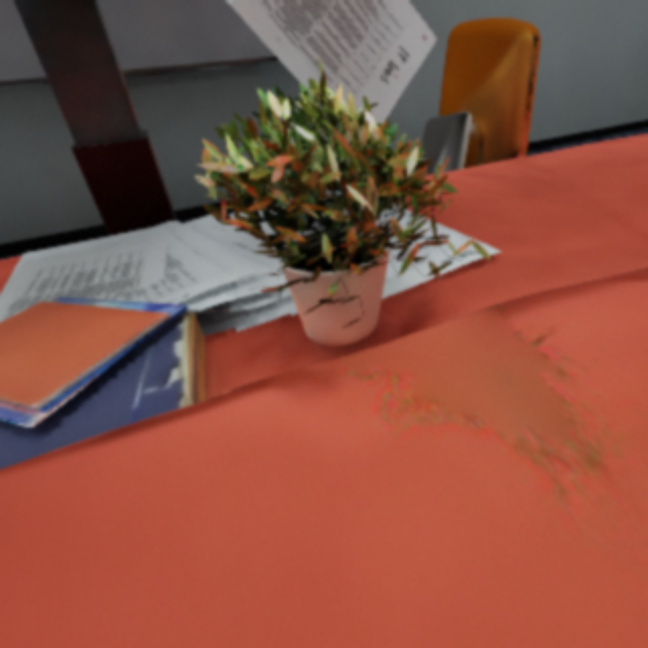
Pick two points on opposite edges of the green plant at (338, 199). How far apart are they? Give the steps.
Physical span ≈ 17.6 cm
Endpoints: (262, 252), (421, 143)
Span in pixels = √((421 − 262)² + (252 − 143)²) = 193 px
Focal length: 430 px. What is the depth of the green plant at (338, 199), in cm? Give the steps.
Distance = focal length × physical span / span in pixels = 430 × 17.6 / 193 = 39.2 cm
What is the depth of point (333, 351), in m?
0.45
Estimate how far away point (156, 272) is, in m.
0.61
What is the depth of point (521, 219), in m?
0.71
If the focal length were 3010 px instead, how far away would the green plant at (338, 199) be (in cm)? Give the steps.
Distance = focal length × physical span / span in pixels = 3010 × 17.6 / 193 = 274.5 cm
